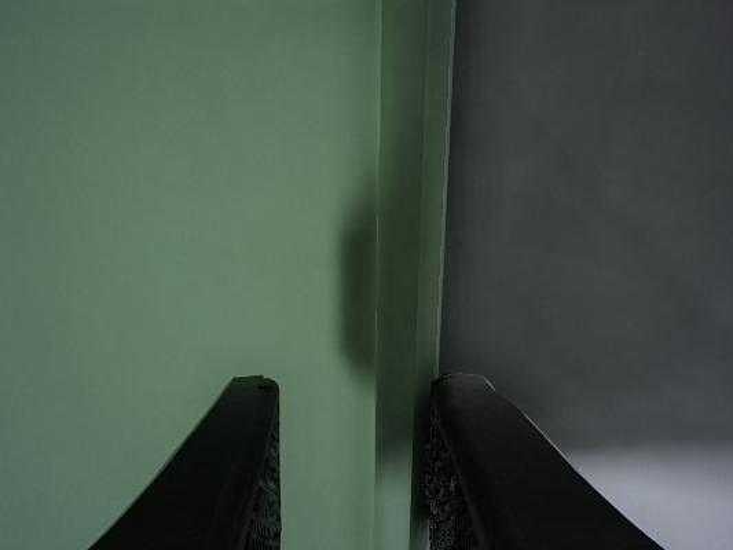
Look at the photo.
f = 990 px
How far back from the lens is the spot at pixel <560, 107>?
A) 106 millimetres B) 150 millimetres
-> A)
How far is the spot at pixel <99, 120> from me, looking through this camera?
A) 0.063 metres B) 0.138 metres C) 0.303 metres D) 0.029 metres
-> B)
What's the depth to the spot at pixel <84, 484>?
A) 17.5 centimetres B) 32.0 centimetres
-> A)
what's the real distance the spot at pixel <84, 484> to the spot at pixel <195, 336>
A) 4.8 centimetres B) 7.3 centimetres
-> A)
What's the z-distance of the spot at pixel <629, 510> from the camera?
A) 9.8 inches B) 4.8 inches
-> B)
